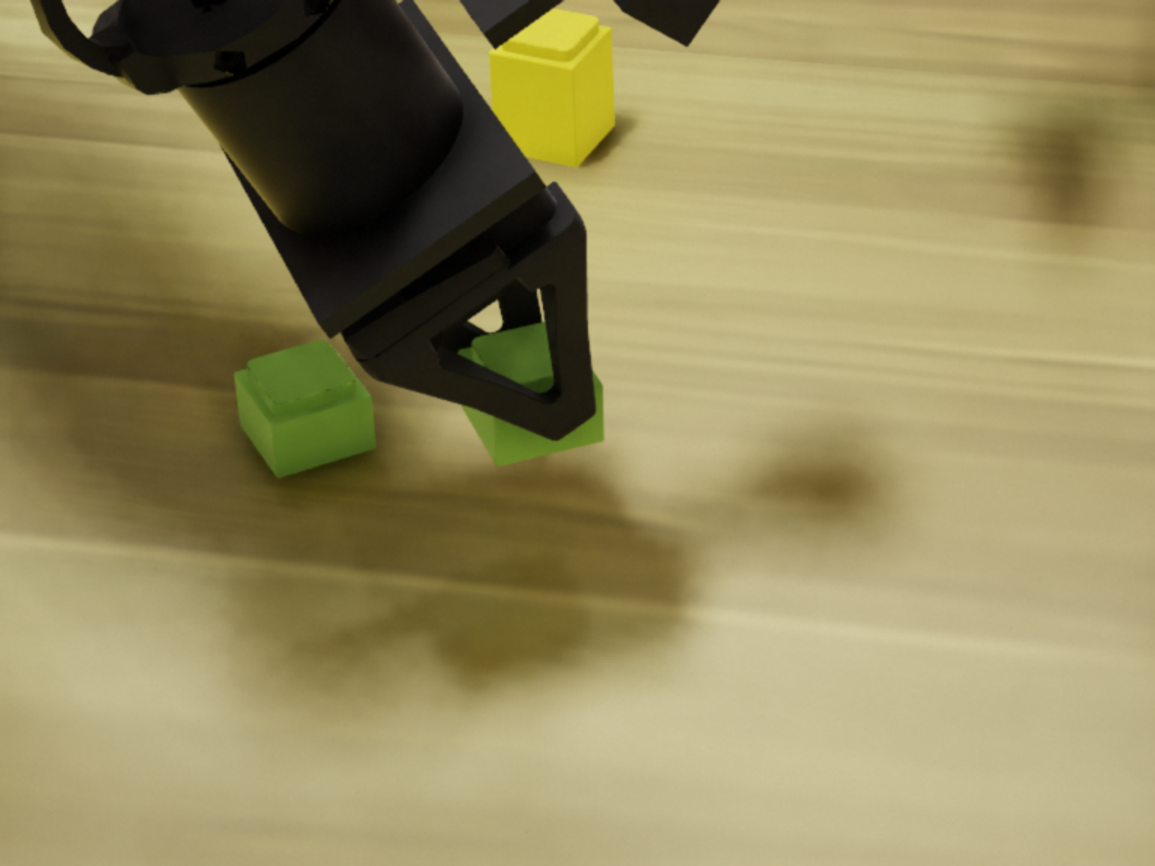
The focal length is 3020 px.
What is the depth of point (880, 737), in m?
0.786
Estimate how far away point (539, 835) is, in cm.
76.0
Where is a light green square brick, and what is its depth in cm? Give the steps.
Pixel: (327, 417)
Endpoints: (287, 349), (321, 464)
Apparent span = √((321 − 287)² + (464 − 349)²) = 120 px
Real span ≈ 3.7 cm
Distance from the camera = focal length × real span ÷ apparent span = 3020 × 3.7 ÷ 120 = 93.1 cm
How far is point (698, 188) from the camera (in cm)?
101.6
